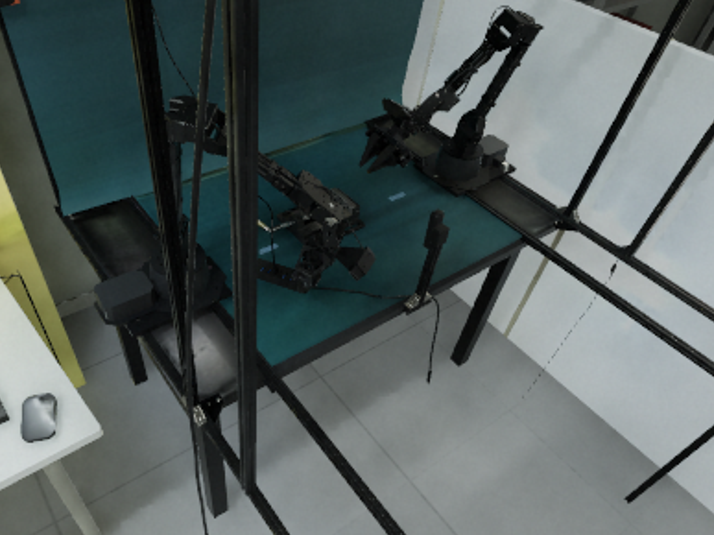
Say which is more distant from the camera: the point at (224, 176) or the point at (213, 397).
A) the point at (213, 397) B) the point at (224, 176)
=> B
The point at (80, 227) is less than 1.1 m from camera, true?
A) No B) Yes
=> A
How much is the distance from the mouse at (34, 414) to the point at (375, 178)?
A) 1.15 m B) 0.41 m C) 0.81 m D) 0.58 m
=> A
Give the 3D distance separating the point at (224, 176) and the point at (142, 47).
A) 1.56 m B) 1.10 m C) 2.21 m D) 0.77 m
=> B
